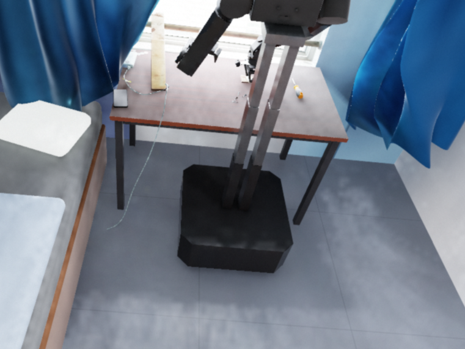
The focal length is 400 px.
Question: How wide is the pillow? Give it in m. Digits only.
Answer: 0.41

Question: the depth at the light wooden plank? Give it in m. Digits only.
Answer: 2.28

Question: What's the straight distance from the pillow near (48, 120) over to the light wooden plank near (160, 47)? Give it in m. Digits only.
Answer: 0.76

